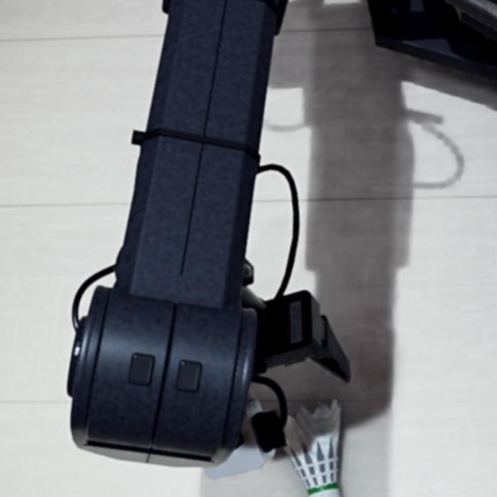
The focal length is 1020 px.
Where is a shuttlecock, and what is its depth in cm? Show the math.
Position in the image: (306, 444)
Edge pixels: (289, 460), (338, 459)
Span in the image = sqrt((338 - 289)^2 + (460 - 459)^2) = 49 px
Real span ≈ 4.0 cm
Distance from the camera = focal length * real span / span in the image = 1020 * 4.0 / 49 = 83.3 cm
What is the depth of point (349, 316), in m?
0.92
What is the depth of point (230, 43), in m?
0.47
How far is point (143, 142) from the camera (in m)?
0.44
